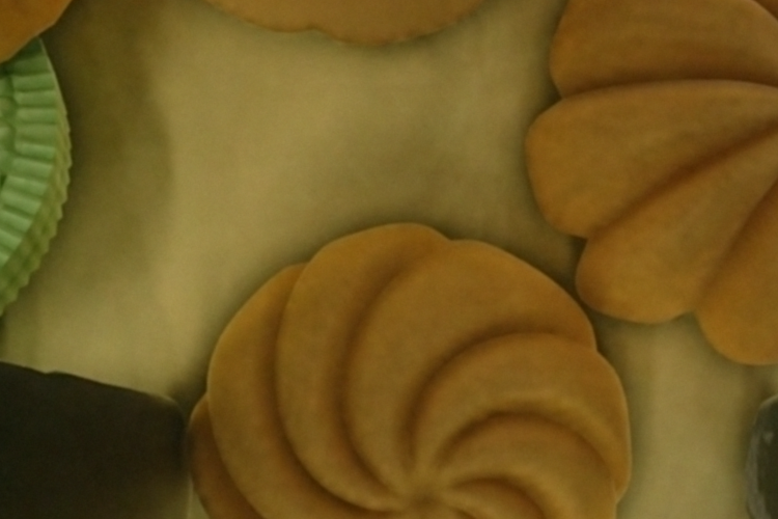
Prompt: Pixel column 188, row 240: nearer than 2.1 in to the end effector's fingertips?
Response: Yes.

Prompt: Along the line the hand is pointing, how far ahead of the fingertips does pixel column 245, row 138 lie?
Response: Still 17 mm.

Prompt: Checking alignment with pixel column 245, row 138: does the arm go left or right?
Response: left

